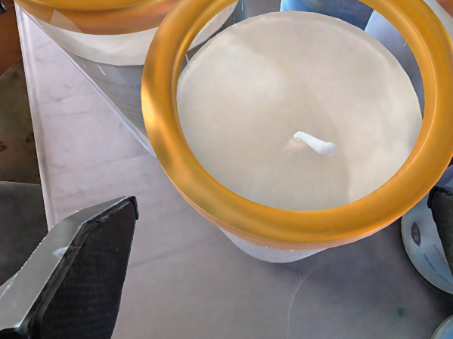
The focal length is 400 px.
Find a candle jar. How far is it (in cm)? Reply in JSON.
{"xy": [254, 99], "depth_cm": 11.0}
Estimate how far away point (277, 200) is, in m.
0.101
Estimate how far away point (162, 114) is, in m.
0.082
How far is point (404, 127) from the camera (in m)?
0.105
